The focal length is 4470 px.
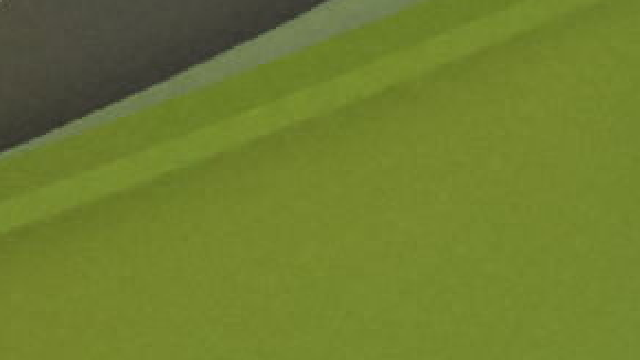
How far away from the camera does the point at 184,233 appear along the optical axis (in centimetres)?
21.3

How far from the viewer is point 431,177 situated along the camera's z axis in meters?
0.219

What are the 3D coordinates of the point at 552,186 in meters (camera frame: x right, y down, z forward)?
(0.012, 0.000, 0.223)

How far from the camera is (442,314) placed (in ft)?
0.727

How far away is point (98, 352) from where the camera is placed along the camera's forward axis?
0.213m

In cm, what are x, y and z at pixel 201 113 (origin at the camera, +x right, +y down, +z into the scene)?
(-0.6, -0.3, 21.0)

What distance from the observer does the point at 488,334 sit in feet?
0.734

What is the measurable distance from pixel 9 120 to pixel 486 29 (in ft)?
0.077

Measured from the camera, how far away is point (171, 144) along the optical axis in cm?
20.9

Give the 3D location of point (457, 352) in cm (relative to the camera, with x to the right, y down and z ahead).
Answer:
(0.7, 0.9, 22.3)

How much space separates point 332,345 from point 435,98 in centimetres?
1.3

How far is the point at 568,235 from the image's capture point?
22.5cm

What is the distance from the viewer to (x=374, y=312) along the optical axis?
0.720 feet

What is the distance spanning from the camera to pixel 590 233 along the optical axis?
0.225 m
